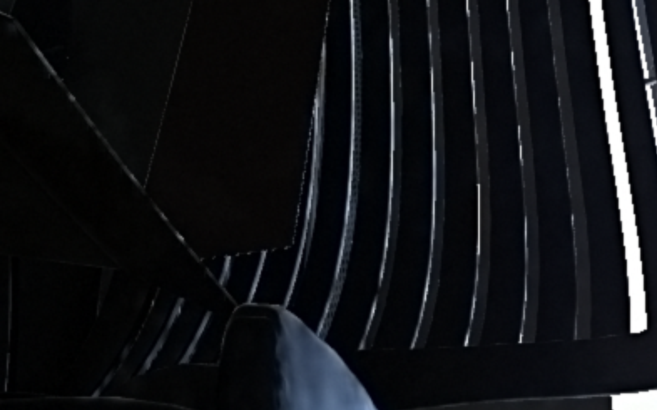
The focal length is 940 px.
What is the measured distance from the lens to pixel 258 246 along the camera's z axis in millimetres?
448

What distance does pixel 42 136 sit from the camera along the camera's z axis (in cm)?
33.8

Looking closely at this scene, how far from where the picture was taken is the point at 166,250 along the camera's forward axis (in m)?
0.374

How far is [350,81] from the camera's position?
625mm

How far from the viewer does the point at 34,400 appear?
44.6cm

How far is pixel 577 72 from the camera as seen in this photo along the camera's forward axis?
594mm

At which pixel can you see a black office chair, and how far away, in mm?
[4,407], 441 mm

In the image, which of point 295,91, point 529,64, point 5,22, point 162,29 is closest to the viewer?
point 5,22

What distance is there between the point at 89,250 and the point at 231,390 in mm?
207

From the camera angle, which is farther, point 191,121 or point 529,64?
point 529,64

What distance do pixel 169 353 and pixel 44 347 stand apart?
0.117m

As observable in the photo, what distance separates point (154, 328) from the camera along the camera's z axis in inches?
21.66

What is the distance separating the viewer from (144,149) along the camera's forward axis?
19.80 inches

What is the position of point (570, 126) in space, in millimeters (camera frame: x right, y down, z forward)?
(186, -61, 740)

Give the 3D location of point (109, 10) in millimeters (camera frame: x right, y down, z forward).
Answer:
(-138, -122, 580)

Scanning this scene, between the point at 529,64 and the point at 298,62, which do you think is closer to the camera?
the point at 298,62

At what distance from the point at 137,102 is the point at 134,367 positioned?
0.148 m

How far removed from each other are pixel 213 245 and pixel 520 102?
1.285 feet
